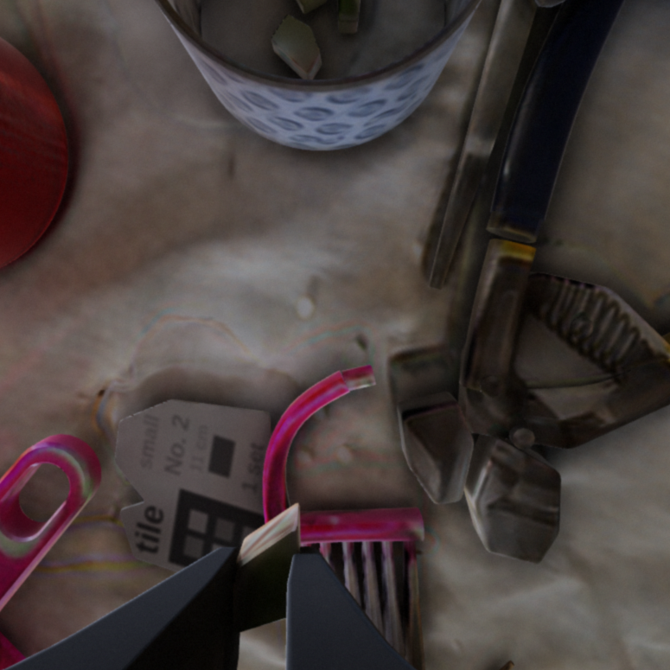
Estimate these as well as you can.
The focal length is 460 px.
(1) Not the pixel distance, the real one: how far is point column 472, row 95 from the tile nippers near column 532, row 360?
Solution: 3.5 inches
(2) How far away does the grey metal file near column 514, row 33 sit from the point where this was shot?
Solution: 5.4 inches
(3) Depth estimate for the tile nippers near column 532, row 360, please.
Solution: 5.8 inches
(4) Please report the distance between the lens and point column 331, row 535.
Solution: 6.0 inches
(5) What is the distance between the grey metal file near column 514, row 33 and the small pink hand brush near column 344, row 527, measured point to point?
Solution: 6.5 inches
